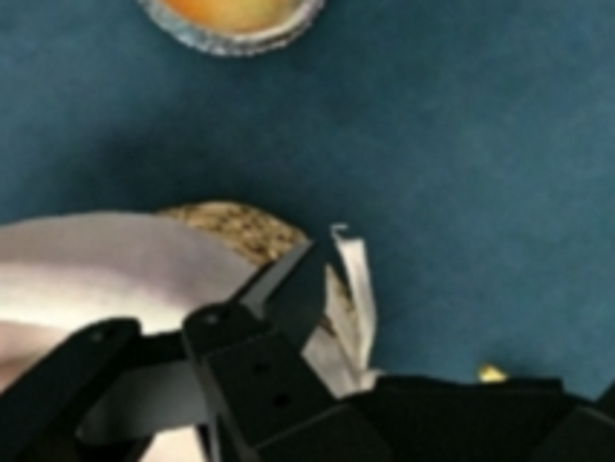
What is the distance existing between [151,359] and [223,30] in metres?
0.157

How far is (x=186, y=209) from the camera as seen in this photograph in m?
0.299

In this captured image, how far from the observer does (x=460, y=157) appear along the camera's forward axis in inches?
10.30

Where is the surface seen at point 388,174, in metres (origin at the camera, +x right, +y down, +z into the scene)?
(0.046, -0.031, 0.275)

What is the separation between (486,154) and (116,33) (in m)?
0.193

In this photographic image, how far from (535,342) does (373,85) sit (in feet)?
0.626

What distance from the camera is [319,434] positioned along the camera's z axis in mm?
67

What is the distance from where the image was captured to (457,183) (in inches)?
10.59

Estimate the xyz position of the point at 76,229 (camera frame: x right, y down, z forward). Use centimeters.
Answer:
(-7.7, -0.4, 22.1)

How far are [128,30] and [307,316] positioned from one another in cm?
19.4

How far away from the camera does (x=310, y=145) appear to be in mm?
277

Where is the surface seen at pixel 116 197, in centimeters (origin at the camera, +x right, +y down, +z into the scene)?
(-9.3, -2.2, 31.3)

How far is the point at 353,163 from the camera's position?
0.276m

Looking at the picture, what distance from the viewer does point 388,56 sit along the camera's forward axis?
9.66 inches

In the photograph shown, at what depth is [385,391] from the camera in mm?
85

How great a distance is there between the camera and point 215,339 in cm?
10.6
